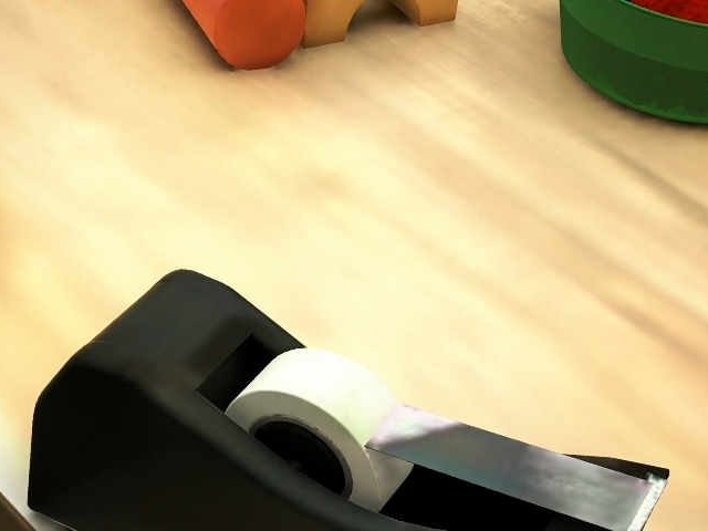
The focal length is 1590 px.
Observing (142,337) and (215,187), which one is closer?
(142,337)

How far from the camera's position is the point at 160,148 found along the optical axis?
570 mm

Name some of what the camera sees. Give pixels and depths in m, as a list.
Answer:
- green bowl [696, 54]: 0.594 m

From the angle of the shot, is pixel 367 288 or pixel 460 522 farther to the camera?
pixel 367 288

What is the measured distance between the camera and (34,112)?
1.906ft

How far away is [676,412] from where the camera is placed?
0.483 m

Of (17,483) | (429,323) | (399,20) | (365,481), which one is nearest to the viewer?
(365,481)

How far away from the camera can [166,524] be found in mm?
398

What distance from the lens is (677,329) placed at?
517 mm

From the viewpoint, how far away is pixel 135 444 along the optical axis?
1.274 feet

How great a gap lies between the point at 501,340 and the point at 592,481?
0.480 feet

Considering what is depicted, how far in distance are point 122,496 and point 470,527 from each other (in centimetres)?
8.8

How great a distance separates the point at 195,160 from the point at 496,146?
11.4 cm

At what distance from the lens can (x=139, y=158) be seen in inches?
22.19

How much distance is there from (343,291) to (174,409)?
0.144m

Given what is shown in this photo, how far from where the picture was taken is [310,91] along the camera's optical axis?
0.614 metres

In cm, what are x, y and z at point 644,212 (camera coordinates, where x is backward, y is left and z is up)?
(-57.0, -10.4, 1.9)

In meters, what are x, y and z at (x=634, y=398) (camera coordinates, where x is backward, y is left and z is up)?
(-0.486, -0.086, -0.041)
